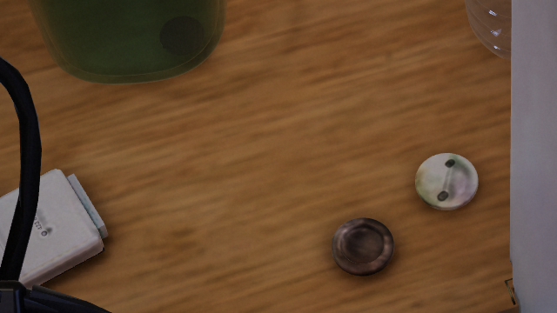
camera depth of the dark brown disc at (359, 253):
0.969 m.
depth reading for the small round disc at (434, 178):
0.984 m.
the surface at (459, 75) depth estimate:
1.016 m.
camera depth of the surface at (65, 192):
0.985 m.
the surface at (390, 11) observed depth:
1.037 m.
